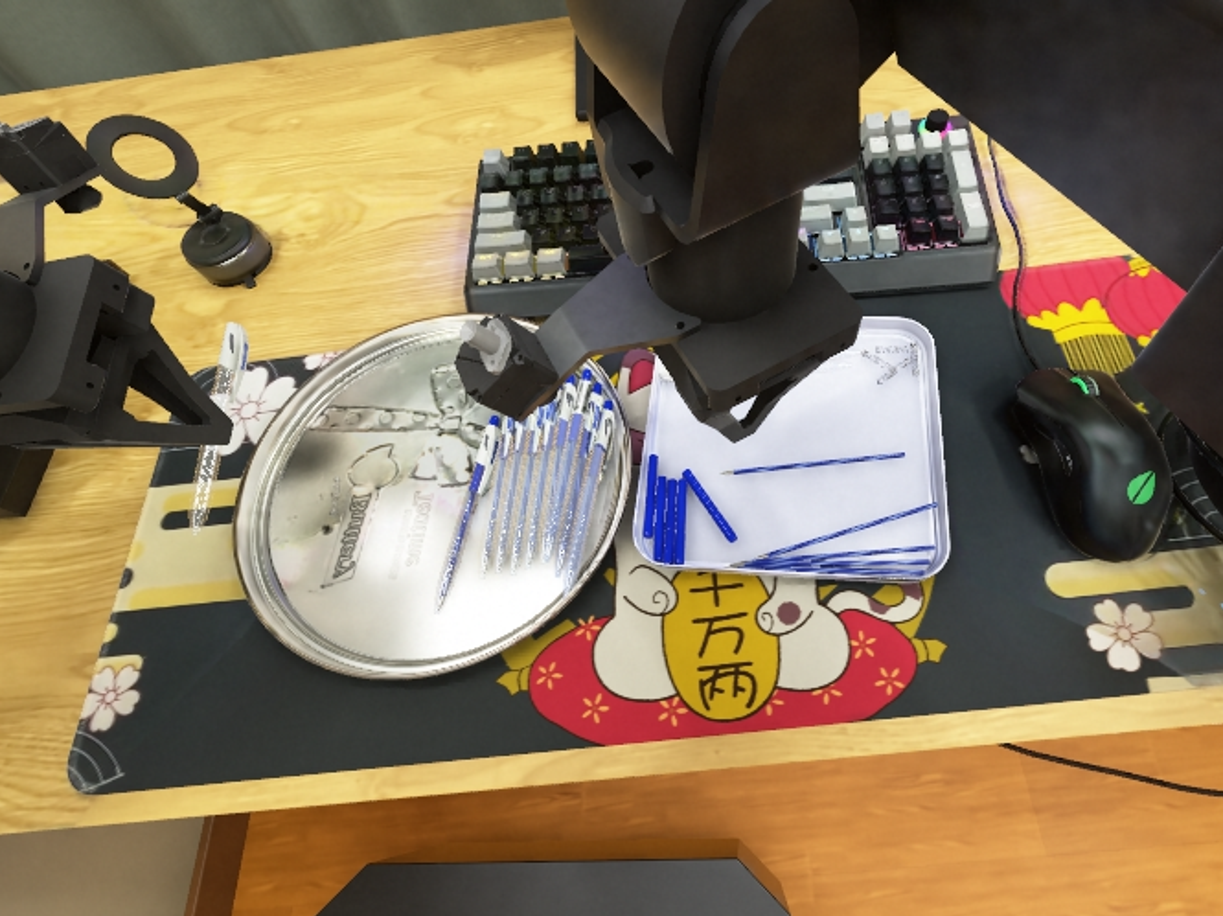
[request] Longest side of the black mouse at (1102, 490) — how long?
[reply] 120 mm
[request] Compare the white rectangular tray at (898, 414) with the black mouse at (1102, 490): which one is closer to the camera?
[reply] the black mouse
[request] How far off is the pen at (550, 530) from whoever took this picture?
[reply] 346 mm
